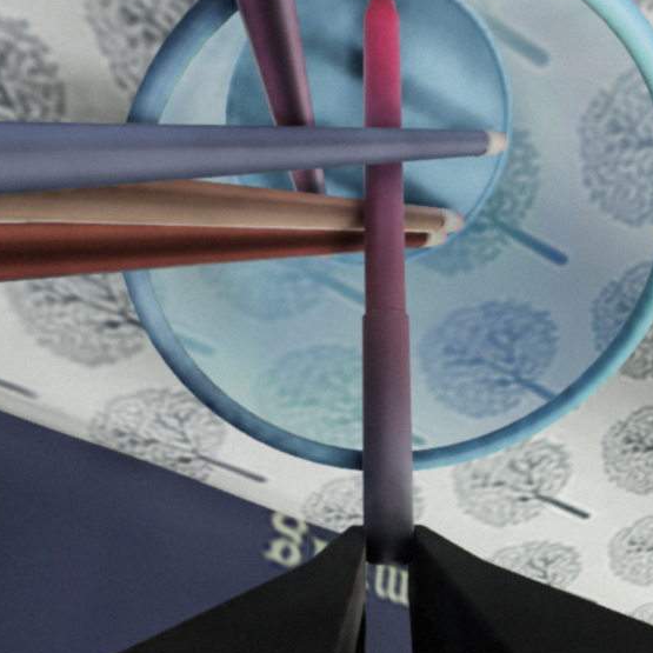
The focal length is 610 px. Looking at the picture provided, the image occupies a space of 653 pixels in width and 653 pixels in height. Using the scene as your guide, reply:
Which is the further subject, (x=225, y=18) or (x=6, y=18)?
(x=6, y=18)

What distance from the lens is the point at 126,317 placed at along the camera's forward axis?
211 millimetres

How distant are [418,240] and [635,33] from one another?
0.307 ft

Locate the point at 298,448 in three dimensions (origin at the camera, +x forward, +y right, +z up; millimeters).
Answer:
(114, -5, -23)

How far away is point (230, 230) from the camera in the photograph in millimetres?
106

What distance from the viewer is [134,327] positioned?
0.213 meters

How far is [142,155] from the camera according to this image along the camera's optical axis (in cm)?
7.1

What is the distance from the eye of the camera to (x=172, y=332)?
10.4 cm

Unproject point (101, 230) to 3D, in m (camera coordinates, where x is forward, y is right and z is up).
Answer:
(0.084, -0.030, 0.013)

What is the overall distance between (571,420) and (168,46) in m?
0.205

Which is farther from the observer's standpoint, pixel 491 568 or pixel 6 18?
pixel 6 18

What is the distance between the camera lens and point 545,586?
0.066 metres

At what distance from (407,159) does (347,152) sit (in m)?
0.025

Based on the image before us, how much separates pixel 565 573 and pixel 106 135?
0.284 metres

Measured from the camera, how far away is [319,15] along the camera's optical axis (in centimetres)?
16.6

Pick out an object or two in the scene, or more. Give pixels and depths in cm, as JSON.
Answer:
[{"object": "blue-grey pencil", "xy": [14, 158], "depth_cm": 5.9}, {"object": "pink-purple stick", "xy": [381, 210], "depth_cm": 12.8}]

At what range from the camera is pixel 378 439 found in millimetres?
110

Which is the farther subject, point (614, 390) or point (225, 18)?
point (614, 390)
